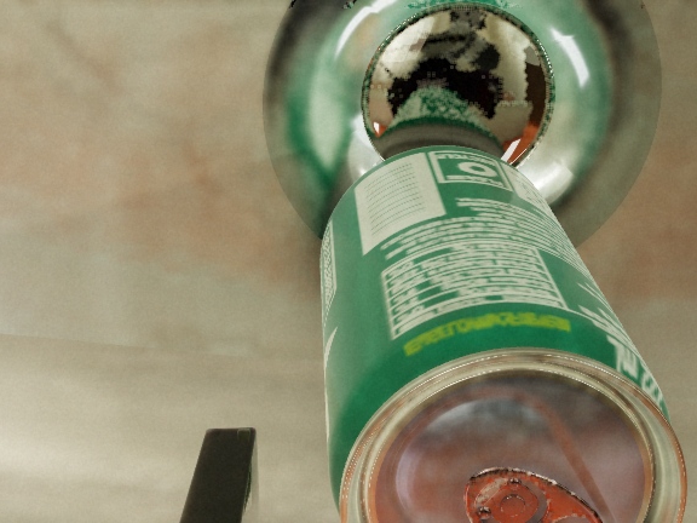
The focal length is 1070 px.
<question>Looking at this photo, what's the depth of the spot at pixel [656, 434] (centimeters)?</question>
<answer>Depth: 16.5 cm.</answer>
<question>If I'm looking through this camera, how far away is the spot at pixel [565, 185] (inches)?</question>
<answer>I'd estimate 10.2 in.</answer>
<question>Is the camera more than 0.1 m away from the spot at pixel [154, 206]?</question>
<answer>yes</answer>
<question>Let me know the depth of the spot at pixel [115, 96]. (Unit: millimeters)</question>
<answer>About 243 mm from the camera.</answer>
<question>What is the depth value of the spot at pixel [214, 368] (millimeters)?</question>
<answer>Maybe 269 mm.</answer>
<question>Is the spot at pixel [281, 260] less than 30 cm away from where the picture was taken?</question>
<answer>yes</answer>
